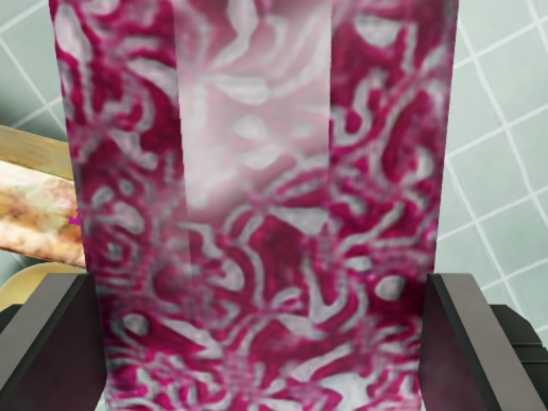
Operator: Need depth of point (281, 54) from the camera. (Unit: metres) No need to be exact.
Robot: roughly 0.08m
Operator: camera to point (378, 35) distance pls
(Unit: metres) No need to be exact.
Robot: roughly 0.08m
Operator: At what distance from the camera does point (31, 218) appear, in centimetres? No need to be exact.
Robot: roughly 33cm
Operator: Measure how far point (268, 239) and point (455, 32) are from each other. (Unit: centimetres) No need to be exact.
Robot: roughly 4cm
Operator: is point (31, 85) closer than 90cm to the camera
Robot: yes
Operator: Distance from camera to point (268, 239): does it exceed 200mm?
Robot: no
